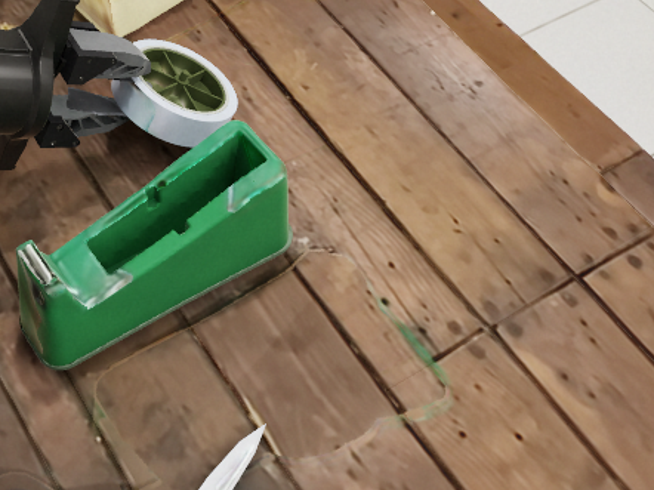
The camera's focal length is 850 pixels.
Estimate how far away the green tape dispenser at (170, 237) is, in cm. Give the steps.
Actual span ≈ 20.7 cm
Opposite edges: (20, 326), (286, 169)
Span in the image = √((286 − 20)² + (326 − 169)²) = 309 px
Distance from the camera = focal length × actual span / span in the image = 850 × 20.7 / 309 = 56.9 cm
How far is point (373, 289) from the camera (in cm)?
63.7
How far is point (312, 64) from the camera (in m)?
0.761
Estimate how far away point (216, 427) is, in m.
0.568
